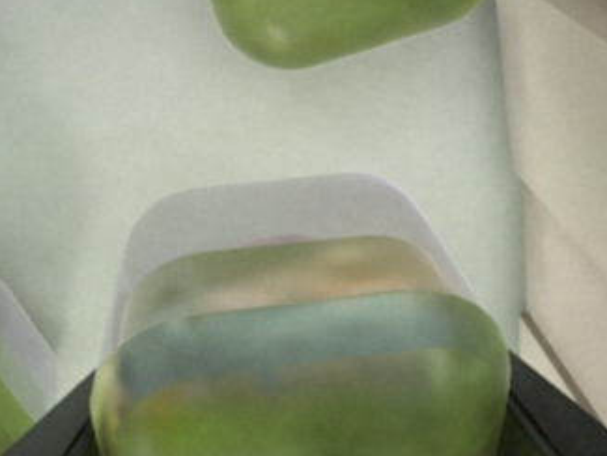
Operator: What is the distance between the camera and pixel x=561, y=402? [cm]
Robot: 7.9
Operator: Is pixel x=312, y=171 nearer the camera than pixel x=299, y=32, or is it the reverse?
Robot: pixel x=299, y=32
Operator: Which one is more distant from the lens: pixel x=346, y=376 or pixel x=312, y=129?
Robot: pixel x=312, y=129
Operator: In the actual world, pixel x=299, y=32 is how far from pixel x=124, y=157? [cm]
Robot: 6.7
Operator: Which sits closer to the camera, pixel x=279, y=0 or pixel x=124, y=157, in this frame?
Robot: pixel x=279, y=0
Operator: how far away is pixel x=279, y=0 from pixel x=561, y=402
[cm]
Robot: 6.4
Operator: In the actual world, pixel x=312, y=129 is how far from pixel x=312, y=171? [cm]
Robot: 1.1
